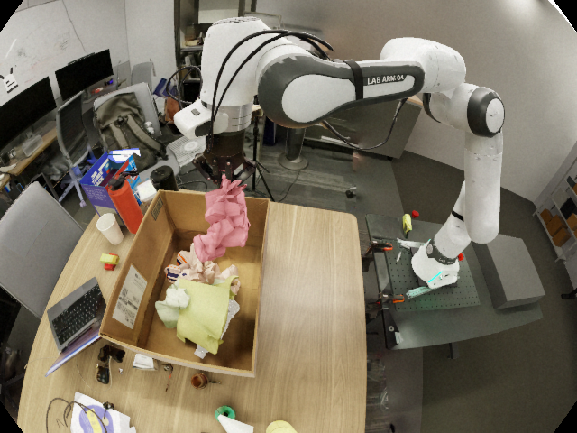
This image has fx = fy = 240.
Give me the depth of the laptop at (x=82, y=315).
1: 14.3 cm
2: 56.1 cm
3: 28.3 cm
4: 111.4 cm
2
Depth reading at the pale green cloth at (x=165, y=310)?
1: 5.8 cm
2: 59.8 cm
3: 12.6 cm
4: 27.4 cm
2
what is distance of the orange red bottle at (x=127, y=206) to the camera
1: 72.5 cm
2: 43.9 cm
1
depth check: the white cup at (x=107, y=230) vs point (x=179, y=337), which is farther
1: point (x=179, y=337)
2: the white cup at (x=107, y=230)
2
